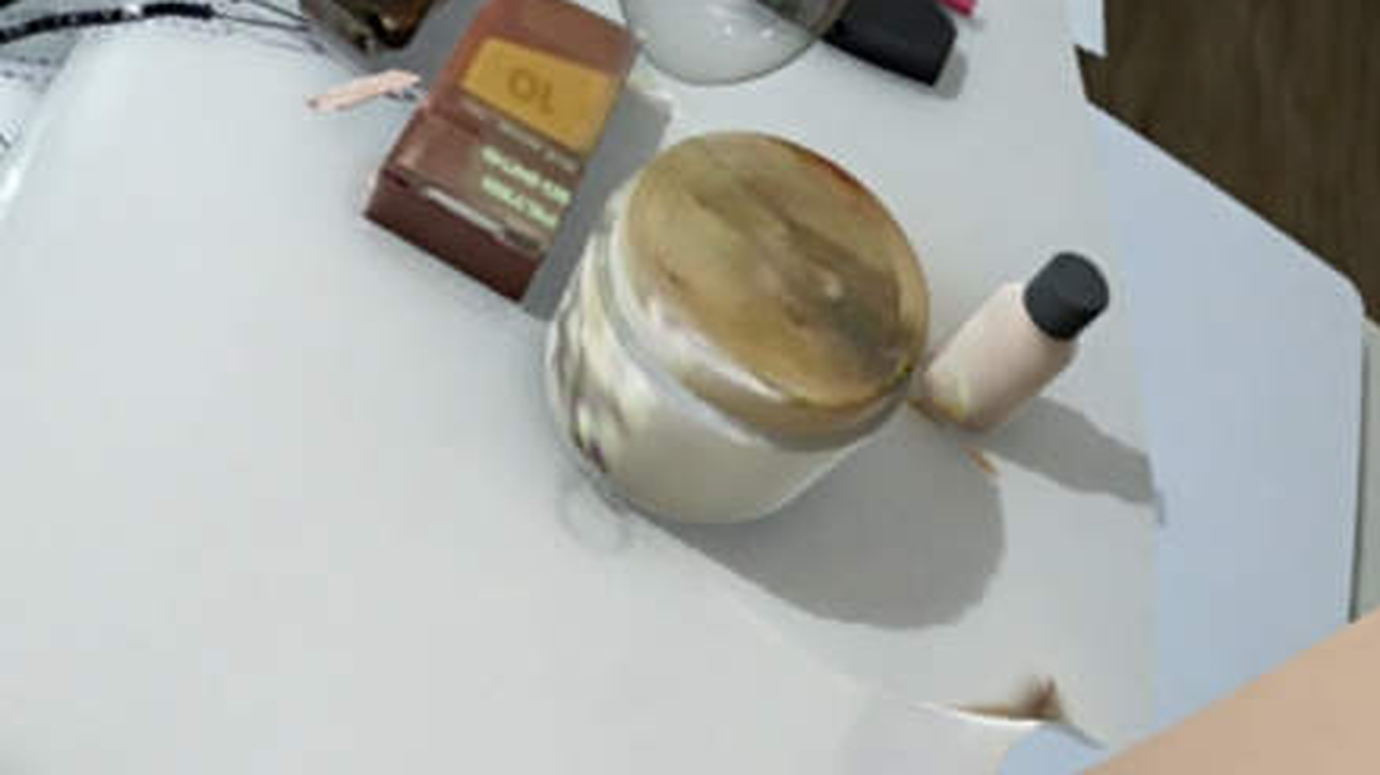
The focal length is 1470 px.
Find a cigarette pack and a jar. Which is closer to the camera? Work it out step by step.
Cigarette pack: at (546, 96), depth ≈ 33.6 cm
Jar: at (801, 278), depth ≈ 28.0 cm
Compare the depths: 28.0 < 33.6
Closer to the camera: jar
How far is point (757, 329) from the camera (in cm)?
26.9
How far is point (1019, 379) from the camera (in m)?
0.316
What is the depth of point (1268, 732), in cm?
19.1
